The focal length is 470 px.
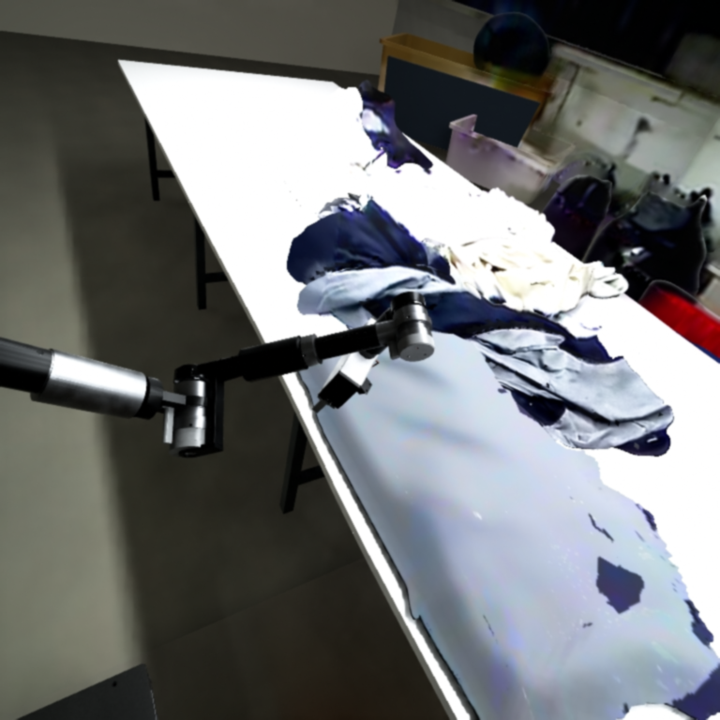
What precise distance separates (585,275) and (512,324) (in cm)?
61.8

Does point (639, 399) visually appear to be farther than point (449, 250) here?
No

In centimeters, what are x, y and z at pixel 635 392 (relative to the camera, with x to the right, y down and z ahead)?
(71.0, 8.3, 120.0)

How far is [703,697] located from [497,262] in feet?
3.90

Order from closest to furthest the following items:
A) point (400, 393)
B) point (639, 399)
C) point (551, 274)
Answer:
1. point (400, 393)
2. point (639, 399)
3. point (551, 274)

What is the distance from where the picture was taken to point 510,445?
96.5cm

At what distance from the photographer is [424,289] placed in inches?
50.34

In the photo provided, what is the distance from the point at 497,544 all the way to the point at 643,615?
265mm

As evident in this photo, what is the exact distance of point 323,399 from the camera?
31.61 inches

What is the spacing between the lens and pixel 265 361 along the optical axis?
0.69 meters

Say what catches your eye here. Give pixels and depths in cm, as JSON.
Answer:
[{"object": "dark navy garment", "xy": [358, 247], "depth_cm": 138.7}]

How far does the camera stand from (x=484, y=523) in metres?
0.81

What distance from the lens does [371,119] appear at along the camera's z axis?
236.0 centimetres

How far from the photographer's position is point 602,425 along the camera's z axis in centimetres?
116.9

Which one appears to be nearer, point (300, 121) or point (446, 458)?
point (446, 458)

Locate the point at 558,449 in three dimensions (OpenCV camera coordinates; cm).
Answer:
(43.2, 19.5, 101.4)

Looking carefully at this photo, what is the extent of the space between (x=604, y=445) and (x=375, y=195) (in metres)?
1.20

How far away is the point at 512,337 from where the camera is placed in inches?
47.65
